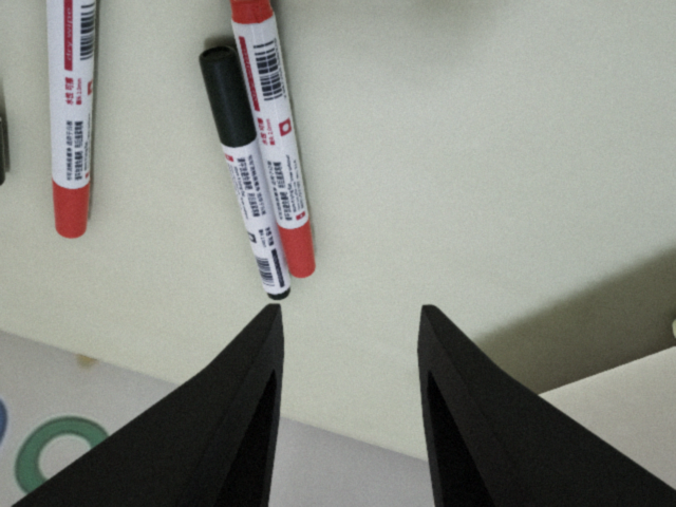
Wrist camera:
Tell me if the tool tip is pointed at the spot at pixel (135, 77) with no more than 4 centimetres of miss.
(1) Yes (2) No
(2)
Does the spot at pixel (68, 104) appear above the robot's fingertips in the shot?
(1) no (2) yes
(2)
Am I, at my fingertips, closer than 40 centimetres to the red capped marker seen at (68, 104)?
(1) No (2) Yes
(2)
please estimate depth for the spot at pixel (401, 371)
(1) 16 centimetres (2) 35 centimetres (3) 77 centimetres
(2)
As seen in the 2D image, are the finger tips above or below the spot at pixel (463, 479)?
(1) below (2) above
(2)
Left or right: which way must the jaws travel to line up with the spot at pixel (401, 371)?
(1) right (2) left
(1)
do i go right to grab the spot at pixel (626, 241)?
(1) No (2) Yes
(2)
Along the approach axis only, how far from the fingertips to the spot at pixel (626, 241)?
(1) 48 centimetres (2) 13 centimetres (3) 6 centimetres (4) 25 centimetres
(2)
